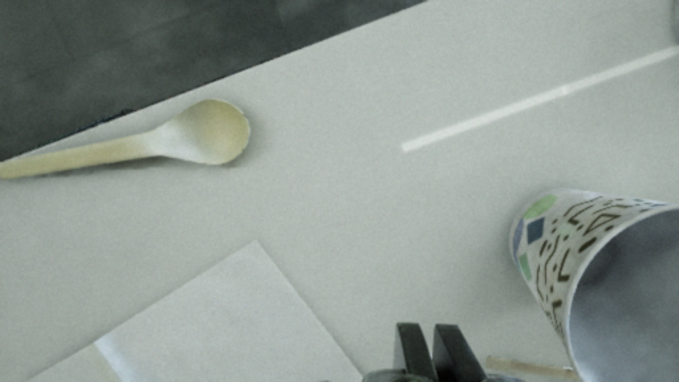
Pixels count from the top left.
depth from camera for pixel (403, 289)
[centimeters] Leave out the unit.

30.6

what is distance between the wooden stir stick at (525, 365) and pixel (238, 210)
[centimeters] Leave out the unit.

19.7

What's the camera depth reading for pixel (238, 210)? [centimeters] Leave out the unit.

29.8

